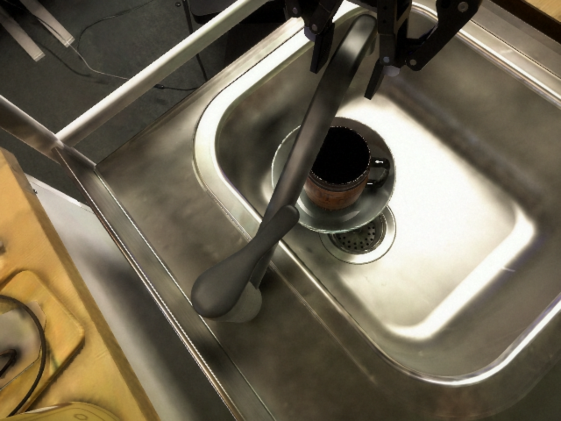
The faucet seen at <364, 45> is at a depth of 29 cm.
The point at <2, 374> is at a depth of 35 cm.
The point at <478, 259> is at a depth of 50 cm.
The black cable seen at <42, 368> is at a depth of 34 cm.
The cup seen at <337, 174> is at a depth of 55 cm.
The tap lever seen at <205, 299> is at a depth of 27 cm.
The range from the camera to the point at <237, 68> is 47 cm.
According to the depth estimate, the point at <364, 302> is 50 cm from the camera.
